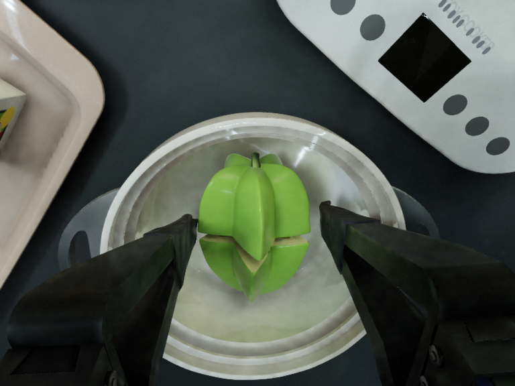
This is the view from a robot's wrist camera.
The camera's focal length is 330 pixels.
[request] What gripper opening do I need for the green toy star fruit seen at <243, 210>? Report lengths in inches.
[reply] 1.9in
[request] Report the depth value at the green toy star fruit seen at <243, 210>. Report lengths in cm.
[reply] 12.9cm
